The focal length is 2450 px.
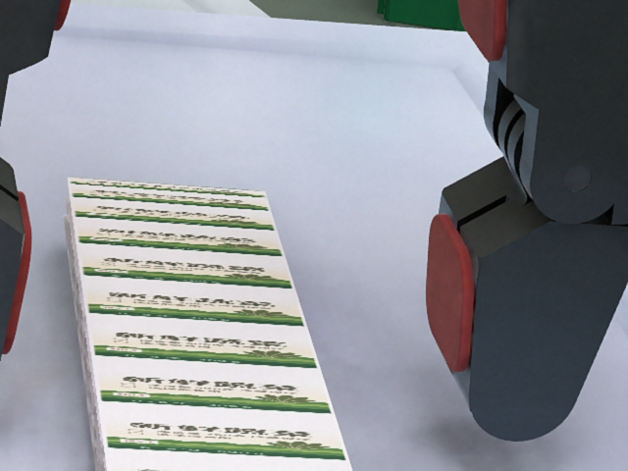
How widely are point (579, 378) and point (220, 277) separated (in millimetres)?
97

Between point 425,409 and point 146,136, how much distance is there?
17.0 cm

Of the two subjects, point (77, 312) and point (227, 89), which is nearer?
point (77, 312)

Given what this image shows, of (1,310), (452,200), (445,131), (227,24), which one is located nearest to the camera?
(1,310)

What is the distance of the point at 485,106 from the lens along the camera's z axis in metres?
0.56

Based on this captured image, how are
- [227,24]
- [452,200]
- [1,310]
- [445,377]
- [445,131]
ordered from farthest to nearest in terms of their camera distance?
1. [227,24]
2. [445,131]
3. [445,377]
4. [452,200]
5. [1,310]

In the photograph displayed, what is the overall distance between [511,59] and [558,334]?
67 mm

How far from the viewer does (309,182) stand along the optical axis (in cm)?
70.4

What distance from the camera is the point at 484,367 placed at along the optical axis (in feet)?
1.77

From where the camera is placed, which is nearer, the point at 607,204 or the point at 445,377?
the point at 607,204

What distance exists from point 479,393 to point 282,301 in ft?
0.21

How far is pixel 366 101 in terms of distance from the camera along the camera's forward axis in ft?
2.53

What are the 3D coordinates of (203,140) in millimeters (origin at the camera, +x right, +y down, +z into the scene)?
(-32, -28, 722)

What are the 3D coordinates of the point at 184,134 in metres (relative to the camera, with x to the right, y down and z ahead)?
(-0.038, -0.030, 0.724)

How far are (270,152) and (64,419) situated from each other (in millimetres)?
186

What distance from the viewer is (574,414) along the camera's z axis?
591 mm

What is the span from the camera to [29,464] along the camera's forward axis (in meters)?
0.53

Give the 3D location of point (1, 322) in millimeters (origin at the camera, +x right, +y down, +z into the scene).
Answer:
(-65, 18, 514)

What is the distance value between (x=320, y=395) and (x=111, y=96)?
22.5 cm

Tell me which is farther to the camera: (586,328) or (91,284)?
(91,284)

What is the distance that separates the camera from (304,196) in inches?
27.29

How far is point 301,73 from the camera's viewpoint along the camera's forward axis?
788 millimetres

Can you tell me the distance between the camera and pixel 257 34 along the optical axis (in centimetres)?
80.5
